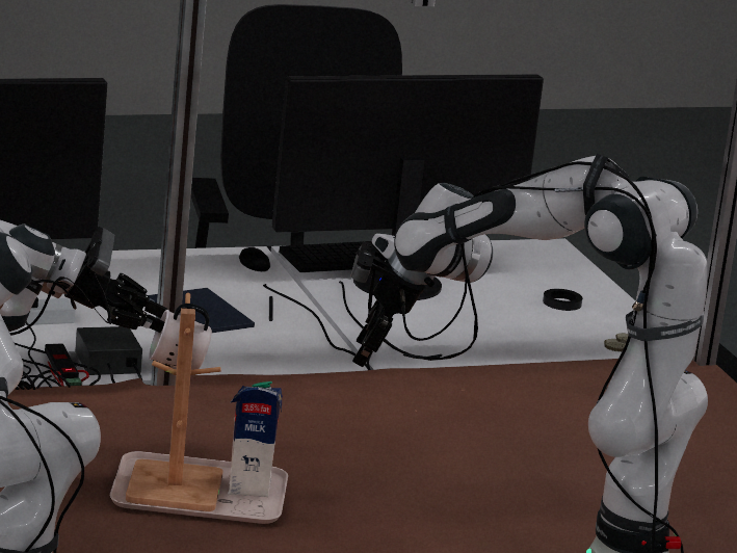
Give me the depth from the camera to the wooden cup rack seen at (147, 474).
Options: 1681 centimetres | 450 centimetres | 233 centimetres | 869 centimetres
450 centimetres
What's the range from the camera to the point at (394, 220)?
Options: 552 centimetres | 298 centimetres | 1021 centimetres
552 centimetres
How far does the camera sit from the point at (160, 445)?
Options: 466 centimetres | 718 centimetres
466 centimetres
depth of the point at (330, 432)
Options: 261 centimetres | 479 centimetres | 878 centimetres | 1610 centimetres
479 centimetres
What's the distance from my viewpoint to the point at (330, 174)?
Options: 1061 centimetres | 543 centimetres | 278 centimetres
543 centimetres
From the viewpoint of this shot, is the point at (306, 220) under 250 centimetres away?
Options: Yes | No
No
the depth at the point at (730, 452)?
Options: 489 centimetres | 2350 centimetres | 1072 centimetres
489 centimetres
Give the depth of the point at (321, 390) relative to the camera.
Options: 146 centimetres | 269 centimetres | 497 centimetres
497 centimetres
